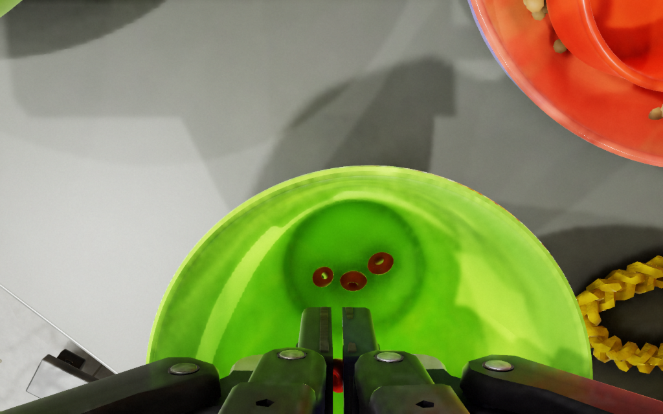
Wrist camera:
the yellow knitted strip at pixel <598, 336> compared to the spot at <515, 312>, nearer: spot at <515, 312>
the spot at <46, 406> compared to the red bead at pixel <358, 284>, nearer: spot at <46, 406>
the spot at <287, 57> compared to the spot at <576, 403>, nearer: spot at <576, 403>
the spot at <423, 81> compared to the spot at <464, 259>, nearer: spot at <464, 259>
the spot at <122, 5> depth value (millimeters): 229
